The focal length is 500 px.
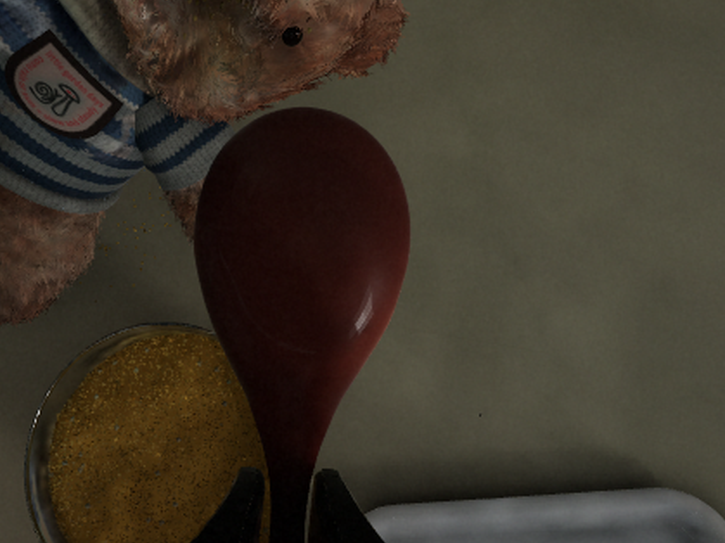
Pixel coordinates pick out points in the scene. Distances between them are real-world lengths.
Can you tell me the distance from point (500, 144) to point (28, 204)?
0.904 feet

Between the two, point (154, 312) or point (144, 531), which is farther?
point (154, 312)

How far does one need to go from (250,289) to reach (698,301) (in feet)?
1.01

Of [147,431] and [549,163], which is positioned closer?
[147,431]

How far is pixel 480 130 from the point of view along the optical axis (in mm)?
349

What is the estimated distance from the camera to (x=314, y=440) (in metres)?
0.10

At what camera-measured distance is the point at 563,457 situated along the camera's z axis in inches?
11.55

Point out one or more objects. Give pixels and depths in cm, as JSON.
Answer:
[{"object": "dark red spoon", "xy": [327, 270], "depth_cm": 8.8}, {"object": "teddy bear", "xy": [78, 97], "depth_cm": 18.0}]

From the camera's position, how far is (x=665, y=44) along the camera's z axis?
0.36m

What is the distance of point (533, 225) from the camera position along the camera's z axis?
1.085ft

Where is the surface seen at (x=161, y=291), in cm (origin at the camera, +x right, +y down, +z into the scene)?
(-13.6, 1.4, 32.0)

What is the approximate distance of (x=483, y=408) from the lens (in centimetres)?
30.0

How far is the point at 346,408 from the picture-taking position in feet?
0.98

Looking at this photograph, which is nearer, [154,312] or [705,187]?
[154,312]

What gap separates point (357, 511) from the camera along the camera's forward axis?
0.304 ft

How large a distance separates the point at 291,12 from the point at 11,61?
0.10 meters

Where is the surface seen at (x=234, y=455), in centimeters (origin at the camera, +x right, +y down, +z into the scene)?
(-6.6, 9.4, 24.1)

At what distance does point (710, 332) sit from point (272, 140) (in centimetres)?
30.9
